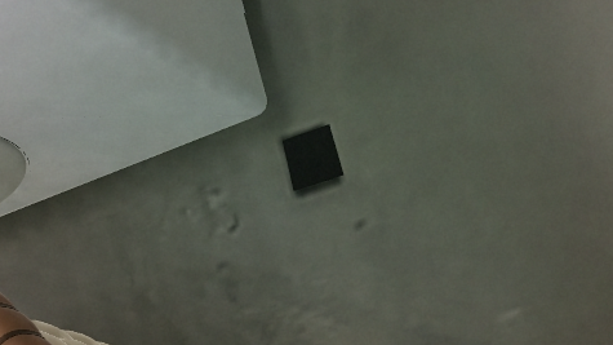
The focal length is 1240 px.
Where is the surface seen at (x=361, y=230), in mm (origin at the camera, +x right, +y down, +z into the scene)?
(17, 17, 376)

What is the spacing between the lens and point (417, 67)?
380mm

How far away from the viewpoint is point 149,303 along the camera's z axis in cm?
39.7

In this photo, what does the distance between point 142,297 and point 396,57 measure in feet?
0.364

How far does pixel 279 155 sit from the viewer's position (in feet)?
1.282

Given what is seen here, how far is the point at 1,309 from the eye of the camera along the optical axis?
23.5 centimetres

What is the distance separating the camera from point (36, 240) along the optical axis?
416 millimetres

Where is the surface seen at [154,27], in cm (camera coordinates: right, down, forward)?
(-3.6, -3.4, 29.3)

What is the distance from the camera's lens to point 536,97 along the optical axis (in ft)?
1.198

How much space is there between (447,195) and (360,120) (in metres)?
0.037

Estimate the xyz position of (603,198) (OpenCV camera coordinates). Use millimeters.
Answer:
(84, 7, 353)

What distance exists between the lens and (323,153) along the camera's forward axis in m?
0.385

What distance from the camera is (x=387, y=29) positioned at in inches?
15.21

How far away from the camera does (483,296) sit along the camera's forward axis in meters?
0.359

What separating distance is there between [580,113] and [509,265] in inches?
1.91
